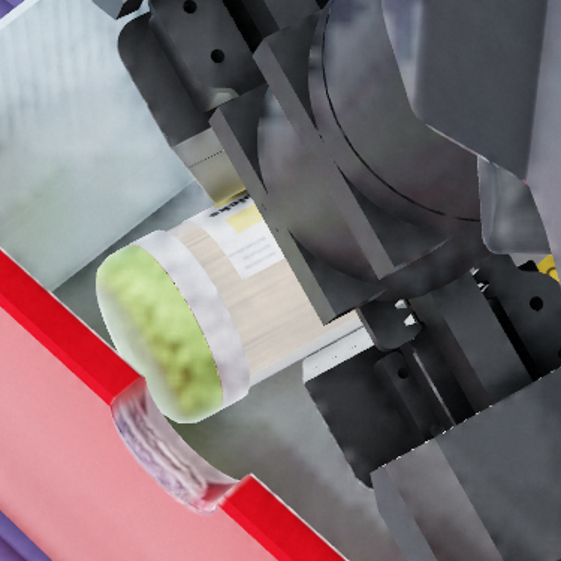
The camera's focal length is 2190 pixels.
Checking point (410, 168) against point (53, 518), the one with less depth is point (410, 168).
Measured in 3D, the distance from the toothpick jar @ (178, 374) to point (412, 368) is 0.06m.
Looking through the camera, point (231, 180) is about 0.52m away.
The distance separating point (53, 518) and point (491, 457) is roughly 0.11m.
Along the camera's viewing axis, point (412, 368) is 0.47m out.
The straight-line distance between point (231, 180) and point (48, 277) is 0.06m.
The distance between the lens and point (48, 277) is 0.56m.
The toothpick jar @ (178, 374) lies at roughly 0.50m from the camera.
